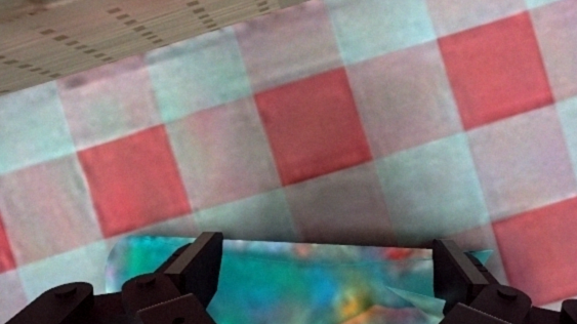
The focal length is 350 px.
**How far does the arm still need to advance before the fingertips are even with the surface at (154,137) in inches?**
0.3 inches

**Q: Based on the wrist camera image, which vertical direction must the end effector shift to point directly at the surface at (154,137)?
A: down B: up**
B

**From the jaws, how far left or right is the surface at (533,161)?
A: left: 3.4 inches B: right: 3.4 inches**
B

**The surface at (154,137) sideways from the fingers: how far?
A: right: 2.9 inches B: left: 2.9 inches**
B

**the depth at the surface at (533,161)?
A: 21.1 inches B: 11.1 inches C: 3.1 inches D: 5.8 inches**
D

